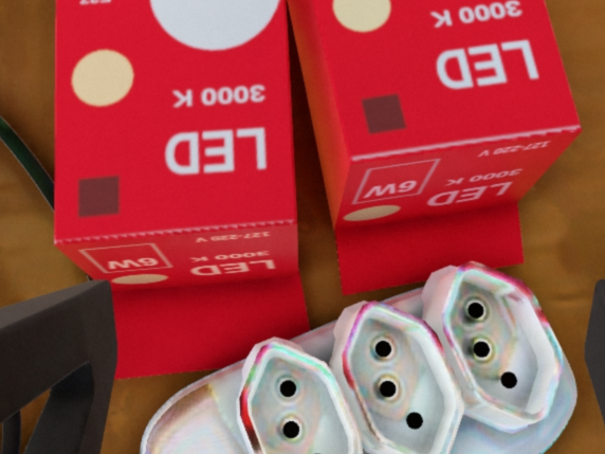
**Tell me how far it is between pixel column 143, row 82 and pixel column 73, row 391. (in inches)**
about 3.8 in

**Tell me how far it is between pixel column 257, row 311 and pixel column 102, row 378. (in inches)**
about 4.4 in

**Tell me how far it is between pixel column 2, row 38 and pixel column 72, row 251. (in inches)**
about 4.1 in

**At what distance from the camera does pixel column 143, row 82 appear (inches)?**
about 7.4 in

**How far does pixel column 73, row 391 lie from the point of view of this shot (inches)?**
about 4.3 in

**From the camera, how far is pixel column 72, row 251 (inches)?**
about 7.2 in

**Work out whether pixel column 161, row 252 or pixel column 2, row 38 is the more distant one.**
pixel column 2, row 38

